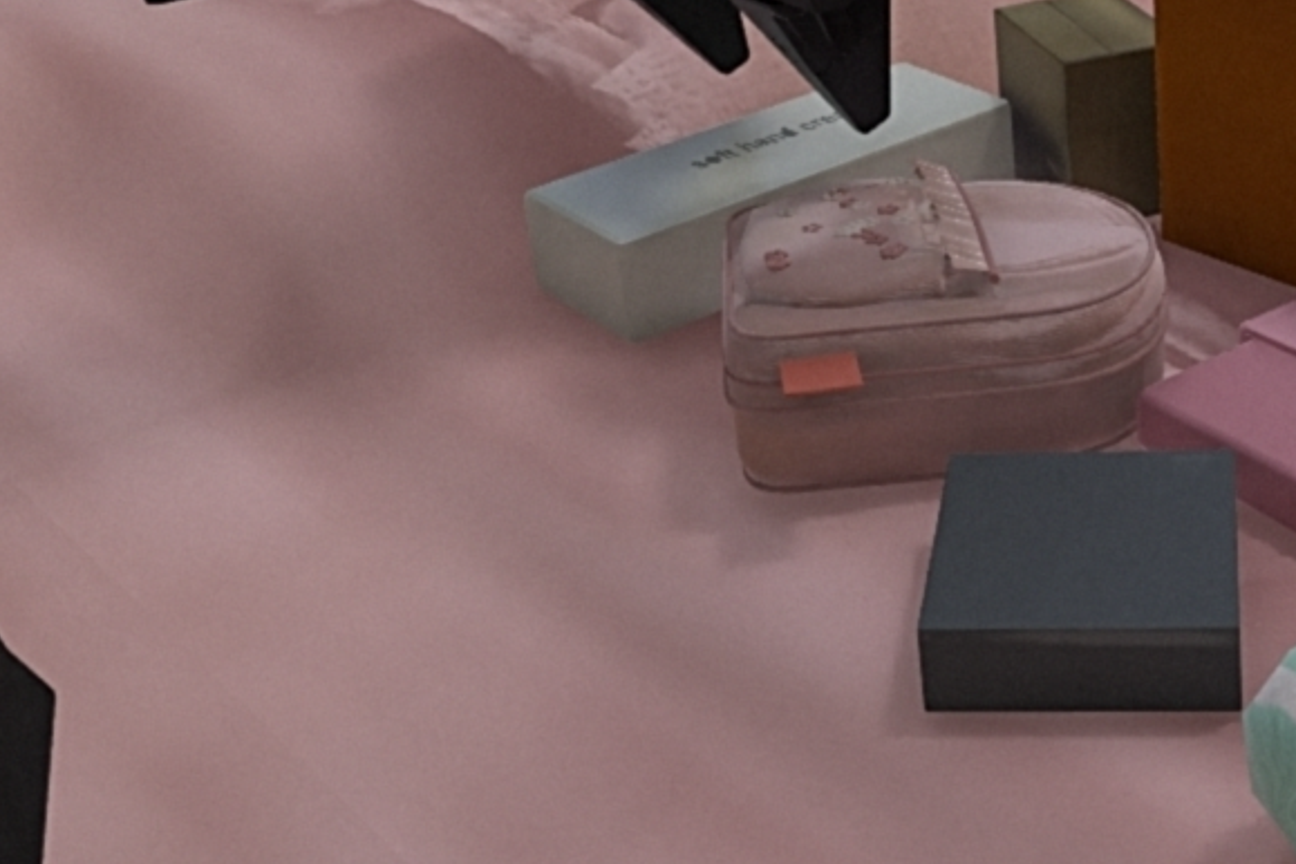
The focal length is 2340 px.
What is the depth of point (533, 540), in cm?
55.5
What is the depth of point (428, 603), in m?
0.53
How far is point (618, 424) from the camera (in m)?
0.60
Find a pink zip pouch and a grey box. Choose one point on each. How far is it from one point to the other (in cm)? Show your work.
Pink zip pouch: at (912, 372), depth ≈ 55.0 cm
Grey box: at (1138, 527), depth ≈ 50.1 cm
Gap in the image plane ≈ 5.6 cm
Depth gap = 55.0 − 50.1 = 4.9 cm
Straight-line distance = √(gap in the image plane² + depth gap²) = √(5.6² + 4.9²) = 7.4 cm
